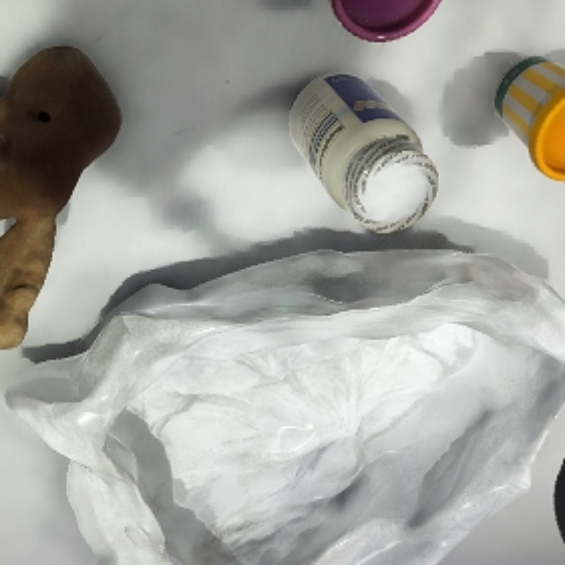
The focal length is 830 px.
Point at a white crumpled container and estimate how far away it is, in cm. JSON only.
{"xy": [366, 391], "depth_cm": 53.8}
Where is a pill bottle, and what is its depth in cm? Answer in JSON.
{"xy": [338, 123], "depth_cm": 36.9}
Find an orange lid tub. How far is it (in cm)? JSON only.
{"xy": [515, 97], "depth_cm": 41.2}
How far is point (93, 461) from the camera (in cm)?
42.2
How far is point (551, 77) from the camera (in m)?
0.40
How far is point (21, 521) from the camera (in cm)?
54.2
